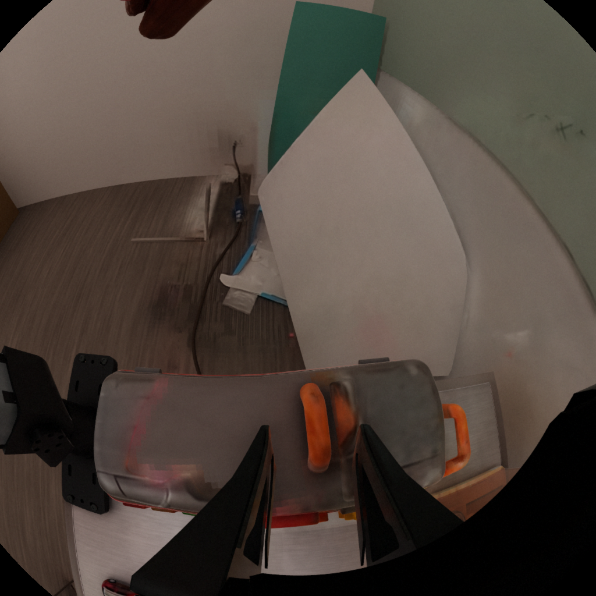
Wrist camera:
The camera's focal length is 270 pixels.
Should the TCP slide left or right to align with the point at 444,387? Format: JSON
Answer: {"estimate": "right"}
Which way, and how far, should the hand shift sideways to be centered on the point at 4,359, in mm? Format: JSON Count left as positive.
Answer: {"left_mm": 238}
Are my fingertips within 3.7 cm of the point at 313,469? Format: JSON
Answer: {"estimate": false}
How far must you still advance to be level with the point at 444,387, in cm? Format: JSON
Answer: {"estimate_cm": 15.3}
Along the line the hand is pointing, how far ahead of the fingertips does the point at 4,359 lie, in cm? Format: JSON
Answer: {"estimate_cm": 1.4}
